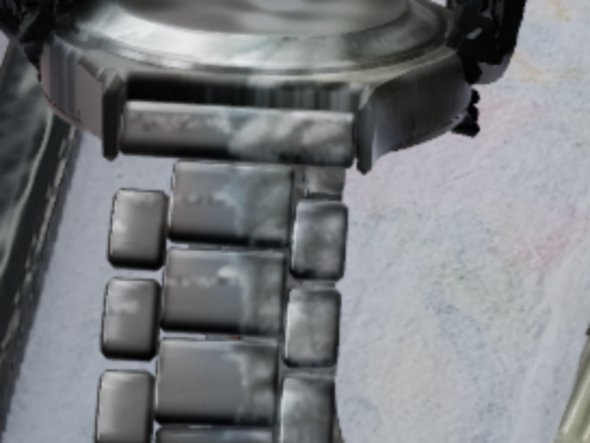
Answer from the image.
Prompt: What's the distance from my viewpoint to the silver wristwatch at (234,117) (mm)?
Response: 122

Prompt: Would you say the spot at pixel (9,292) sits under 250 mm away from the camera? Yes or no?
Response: no

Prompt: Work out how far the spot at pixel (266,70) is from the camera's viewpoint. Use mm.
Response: 126

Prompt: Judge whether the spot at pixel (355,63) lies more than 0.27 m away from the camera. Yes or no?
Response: no

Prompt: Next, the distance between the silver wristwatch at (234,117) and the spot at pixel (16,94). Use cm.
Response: 29.0

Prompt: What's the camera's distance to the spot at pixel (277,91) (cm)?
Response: 12.5

